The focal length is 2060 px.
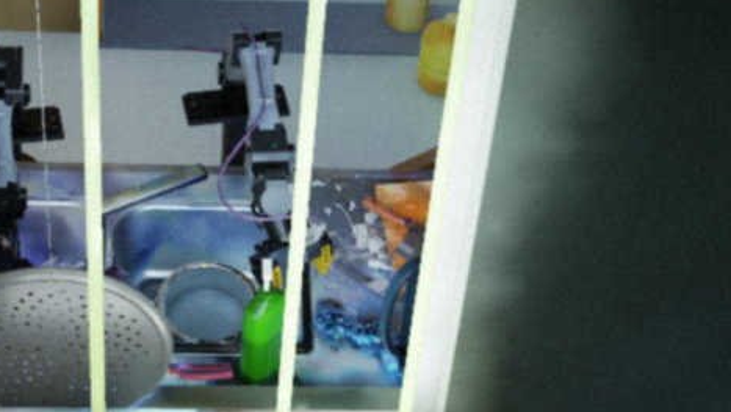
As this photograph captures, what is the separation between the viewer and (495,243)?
3061 millimetres

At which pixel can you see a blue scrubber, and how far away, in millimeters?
(334, 325), 3807 millimeters

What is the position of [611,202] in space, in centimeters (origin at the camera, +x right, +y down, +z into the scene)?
(36.0, -0.5, 300.8)

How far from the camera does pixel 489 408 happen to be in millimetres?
3356

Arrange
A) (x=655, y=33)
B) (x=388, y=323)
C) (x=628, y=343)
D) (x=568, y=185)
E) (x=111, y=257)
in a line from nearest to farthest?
(x=655, y=33) < (x=568, y=185) < (x=628, y=343) < (x=388, y=323) < (x=111, y=257)

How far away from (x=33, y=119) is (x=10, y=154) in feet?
1.206

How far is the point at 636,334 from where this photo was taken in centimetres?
323.5

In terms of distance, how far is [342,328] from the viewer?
3809 mm

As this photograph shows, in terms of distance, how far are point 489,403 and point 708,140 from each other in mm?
660

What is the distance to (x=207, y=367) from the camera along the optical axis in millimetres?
3598

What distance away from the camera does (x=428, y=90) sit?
17.901 feet

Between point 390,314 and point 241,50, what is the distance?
0.564 m

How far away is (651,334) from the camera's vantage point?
10.620 ft

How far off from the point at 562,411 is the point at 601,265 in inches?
14.25

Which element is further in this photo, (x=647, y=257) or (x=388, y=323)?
(x=388, y=323)

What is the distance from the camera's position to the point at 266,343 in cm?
365.1

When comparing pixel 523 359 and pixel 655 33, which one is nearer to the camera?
pixel 655 33

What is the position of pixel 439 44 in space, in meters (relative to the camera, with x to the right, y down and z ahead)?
(0.192, -0.420, 5.353)
